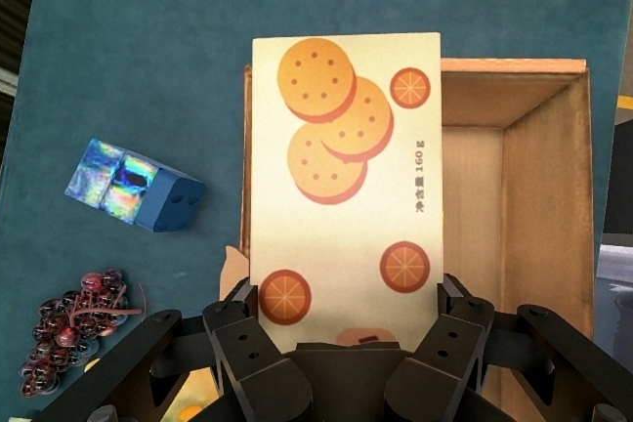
Is the blue box located at column 95, row 183 on the gripper's right or left side?
Options: right | left
-> left
What's the approach-axis offset to the blue box located at column 95, row 183 from the fingertips?
Options: 12.5 centimetres | 8.0 centimetres
-> 12.5 centimetres
For the blue box located at column 95, row 183, give the up-or-down offset from the gripper's boresight in the wrist image.
Options: 3.9 centimetres up | 3.9 centimetres down
-> 3.9 centimetres up
